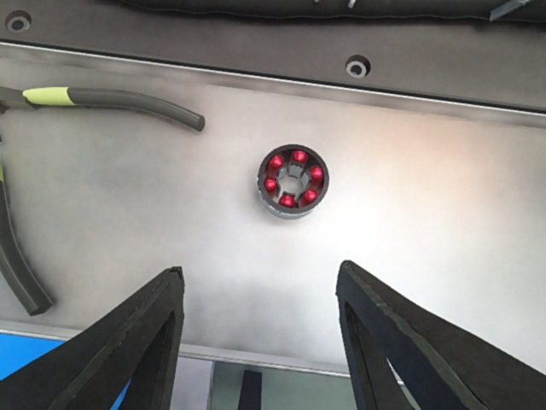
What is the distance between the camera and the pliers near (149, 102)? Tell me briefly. I'd estimate 15.4 centimeters.
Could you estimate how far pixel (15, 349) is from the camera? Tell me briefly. It's about 26.0 centimeters away.
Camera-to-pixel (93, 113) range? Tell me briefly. Close to 16.5 centimeters.
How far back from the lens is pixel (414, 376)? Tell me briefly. Pixel (414, 376) sits about 5.1 centimeters away.
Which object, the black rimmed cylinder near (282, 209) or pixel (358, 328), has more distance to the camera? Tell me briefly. The black rimmed cylinder near (282, 209).
